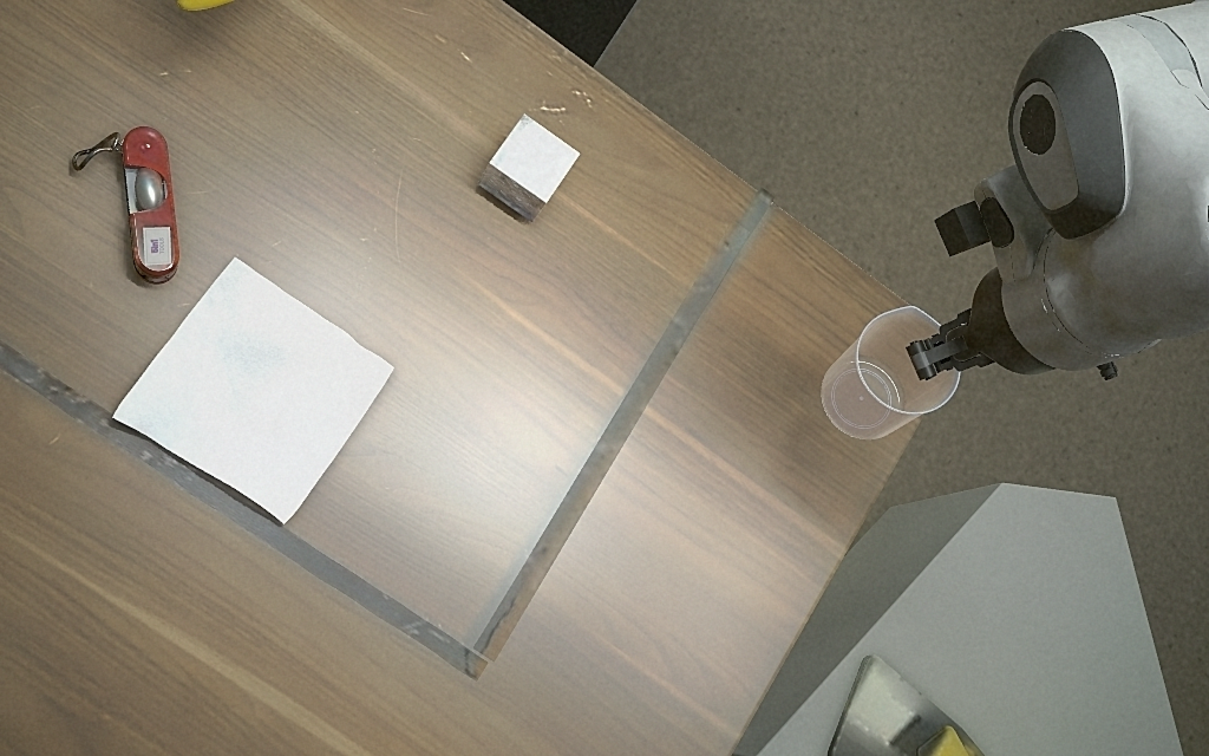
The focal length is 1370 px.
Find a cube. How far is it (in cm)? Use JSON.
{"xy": [528, 173], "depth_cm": 106.3}
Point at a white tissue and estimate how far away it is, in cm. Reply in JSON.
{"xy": [267, 418], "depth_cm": 102.1}
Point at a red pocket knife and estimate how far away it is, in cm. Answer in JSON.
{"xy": [146, 174], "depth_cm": 100.5}
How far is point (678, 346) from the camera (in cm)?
112.5
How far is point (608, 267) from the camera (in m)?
1.12
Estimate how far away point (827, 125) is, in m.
2.21
